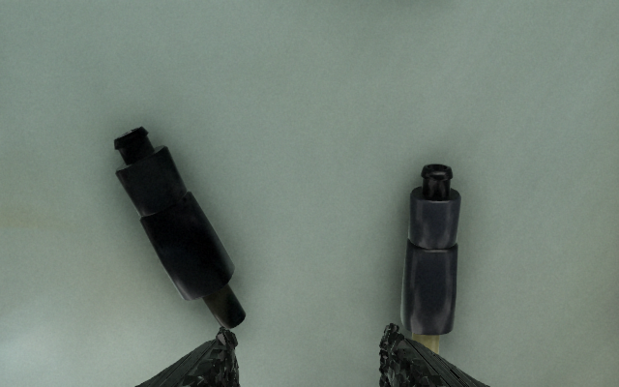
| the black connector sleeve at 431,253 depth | 0.164 m. |
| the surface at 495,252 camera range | 0.181 m. |
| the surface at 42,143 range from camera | 0.170 m. |
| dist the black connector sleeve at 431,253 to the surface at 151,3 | 0.106 m. |
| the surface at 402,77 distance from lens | 0.160 m. |
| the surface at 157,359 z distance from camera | 0.199 m. |
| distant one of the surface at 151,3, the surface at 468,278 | The surface at 468,278. |
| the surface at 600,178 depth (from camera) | 0.171 m. |
